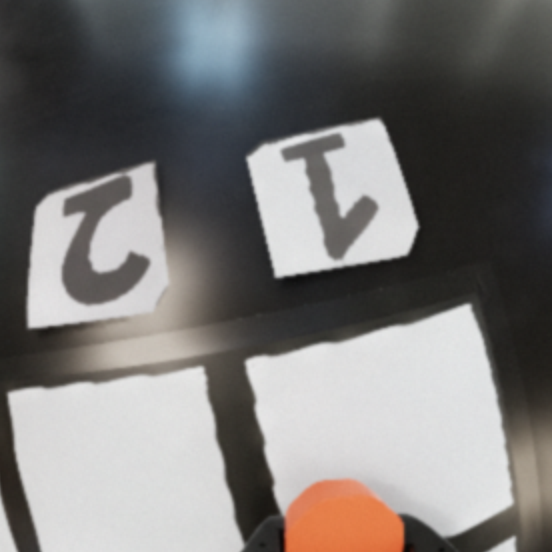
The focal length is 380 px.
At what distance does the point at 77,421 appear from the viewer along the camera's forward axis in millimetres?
120

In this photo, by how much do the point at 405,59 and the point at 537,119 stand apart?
0.079m

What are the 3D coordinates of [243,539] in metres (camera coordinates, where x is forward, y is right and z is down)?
(0.109, -0.012, 0.091)

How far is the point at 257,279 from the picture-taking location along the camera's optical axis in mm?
135

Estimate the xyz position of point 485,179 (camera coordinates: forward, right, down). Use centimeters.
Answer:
(14.5, 9.2, -4.2)

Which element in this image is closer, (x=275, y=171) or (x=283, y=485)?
(x=283, y=485)

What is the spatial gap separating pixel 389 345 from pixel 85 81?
0.633 ft

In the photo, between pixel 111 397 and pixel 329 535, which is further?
pixel 111 397

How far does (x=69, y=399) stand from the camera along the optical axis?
12.2cm

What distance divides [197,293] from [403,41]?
167mm

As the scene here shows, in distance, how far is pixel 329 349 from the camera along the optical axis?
12.7 cm

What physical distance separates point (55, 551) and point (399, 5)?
326 millimetres

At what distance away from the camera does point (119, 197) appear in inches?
5.58

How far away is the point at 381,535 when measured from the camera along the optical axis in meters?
0.077

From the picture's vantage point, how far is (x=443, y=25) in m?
0.173

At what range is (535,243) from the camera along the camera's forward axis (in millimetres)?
137

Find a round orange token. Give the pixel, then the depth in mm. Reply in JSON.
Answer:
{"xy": [349, 537], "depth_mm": 78}
